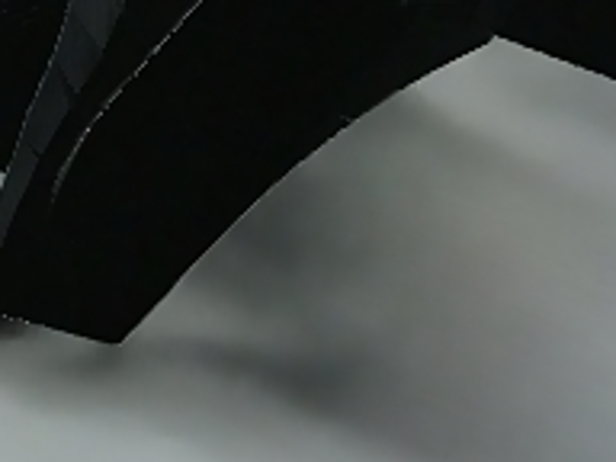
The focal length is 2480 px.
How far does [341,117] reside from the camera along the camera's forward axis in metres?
0.315

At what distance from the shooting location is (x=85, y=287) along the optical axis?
32.6cm

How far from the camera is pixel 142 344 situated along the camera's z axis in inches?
13.43

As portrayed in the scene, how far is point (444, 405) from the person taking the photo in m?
0.331

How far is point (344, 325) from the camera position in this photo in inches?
13.63

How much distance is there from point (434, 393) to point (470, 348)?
1.2 centimetres

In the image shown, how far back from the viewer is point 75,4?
30.6 centimetres

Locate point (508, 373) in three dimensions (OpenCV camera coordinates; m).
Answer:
(0.027, 0.019, 0.337)

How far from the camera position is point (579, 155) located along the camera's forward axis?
386 mm

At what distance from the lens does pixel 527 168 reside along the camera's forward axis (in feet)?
1.255

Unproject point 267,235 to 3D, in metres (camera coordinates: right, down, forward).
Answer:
(-0.006, 0.001, 0.365)

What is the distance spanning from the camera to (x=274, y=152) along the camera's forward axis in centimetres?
31.9

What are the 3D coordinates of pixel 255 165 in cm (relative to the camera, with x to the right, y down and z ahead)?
(-0.7, -0.9, 32.1)
